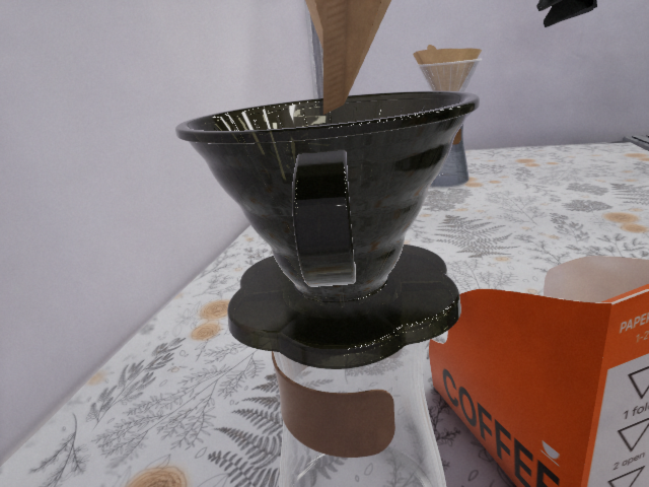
Q: how much deeper in the frame is the surface at (x=577, y=223) than the surface at (x=29, y=468)
A: About 296 millimeters.
Q: For the log: distance between the dark dripper near (x=311, y=208) and the brown coffee filter near (x=346, y=55)?
A: About 74 millimeters.
Q: If you stretched a string from the surface at (x=490, y=26) straight to the surface at (x=577, y=223), how long would it be?
A: About 644 millimeters.
